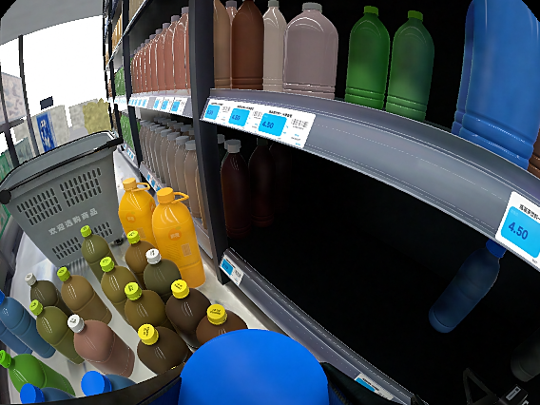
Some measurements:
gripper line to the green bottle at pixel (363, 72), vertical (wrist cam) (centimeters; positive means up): 30.0
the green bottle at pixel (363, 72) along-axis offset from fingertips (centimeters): 28.1
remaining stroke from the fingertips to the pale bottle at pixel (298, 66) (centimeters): 27.9
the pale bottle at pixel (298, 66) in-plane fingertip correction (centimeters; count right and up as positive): 5.5, 29.8
